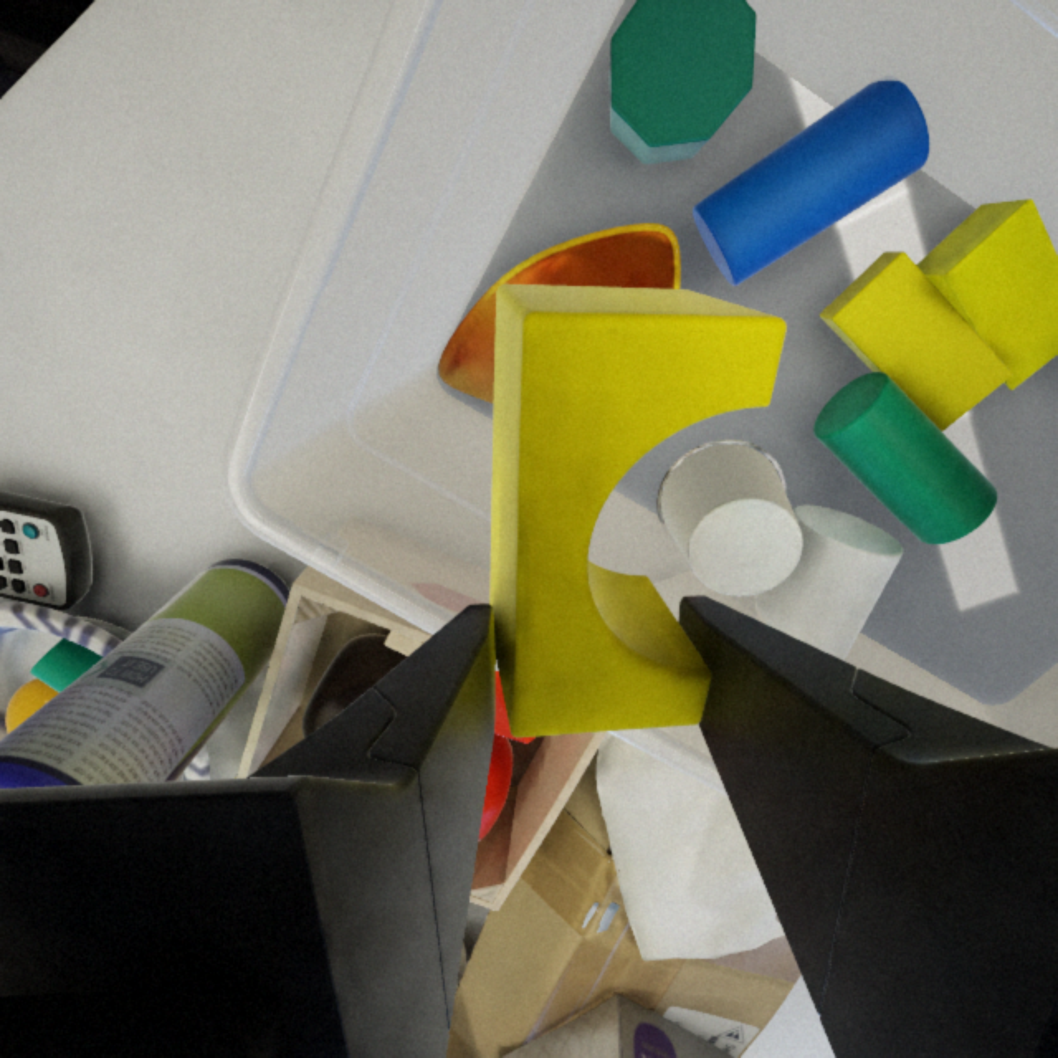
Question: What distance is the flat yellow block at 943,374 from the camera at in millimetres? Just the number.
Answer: 216

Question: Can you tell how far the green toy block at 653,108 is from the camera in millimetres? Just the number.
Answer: 174

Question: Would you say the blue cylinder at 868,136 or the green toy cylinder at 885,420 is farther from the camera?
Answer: green toy cylinder

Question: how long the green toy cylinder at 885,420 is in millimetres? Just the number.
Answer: 66

